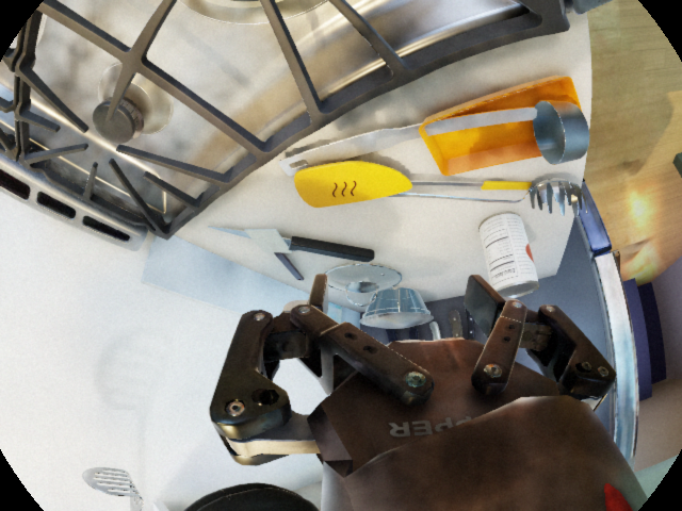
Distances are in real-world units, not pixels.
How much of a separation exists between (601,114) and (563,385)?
5.840ft

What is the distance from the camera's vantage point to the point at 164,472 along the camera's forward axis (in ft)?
0.95

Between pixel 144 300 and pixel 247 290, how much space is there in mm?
223

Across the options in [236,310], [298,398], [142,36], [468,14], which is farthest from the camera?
[298,398]

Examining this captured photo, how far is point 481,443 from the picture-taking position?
0.03 meters

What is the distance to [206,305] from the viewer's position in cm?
47.4

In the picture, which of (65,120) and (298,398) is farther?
(298,398)

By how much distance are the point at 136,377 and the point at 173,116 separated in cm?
39.7

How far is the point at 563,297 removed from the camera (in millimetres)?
538

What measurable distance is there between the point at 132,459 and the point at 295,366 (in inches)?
17.41

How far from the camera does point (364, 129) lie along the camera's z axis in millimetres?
239

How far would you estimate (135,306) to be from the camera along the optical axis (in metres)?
0.36

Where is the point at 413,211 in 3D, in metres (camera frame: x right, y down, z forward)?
(0.101, -0.061, 0.361)

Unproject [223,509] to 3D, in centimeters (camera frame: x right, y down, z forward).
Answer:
(-6.6, 14.2, 9.2)

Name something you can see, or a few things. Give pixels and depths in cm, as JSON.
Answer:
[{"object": "black-handled kitchen knife", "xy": [344, 253], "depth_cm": 44.8}, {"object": "metal bowl", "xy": [374, 319], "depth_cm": 62.8}, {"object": "yellow spatula", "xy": [364, 185], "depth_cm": 28.1}, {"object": "metal utensil", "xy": [569, 126], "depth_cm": 14.4}, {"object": "pasta server", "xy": [553, 183], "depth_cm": 24.6}, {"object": "can", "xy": [506, 232], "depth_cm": 33.1}]

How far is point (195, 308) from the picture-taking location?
18.00 inches

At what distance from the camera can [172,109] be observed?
9.01 inches

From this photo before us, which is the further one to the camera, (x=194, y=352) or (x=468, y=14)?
(x=194, y=352)
